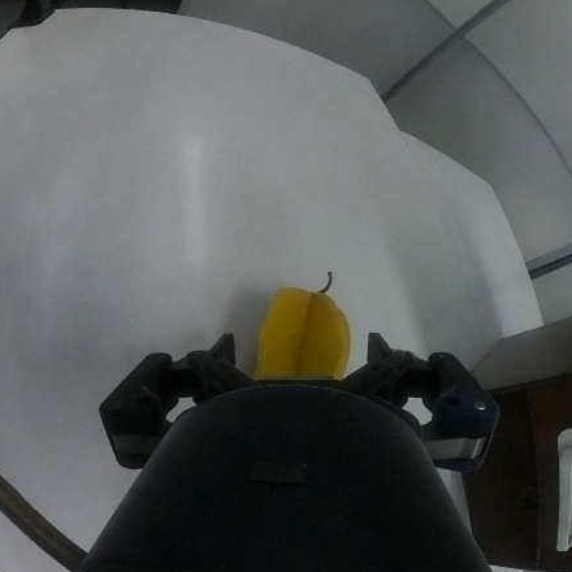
Q1. What's the 3D distance the spot at 356,518 to the spot at 479,528?
Options: 49 cm | 27 cm | 89 cm
A1. 49 cm

Q2. Is the spot at 356,518 less than 6 cm away from where the picture was taken?
Options: No | Yes
A2. Yes

Q3. Say whether the spot at 410,394 sits closer to the lens than the spot at 359,568 does.
Options: Yes | No
A3. No

Q4. Tell me if the spot at 384,5 is farther away than the spot at 360,388.
Options: No | Yes
A4. Yes

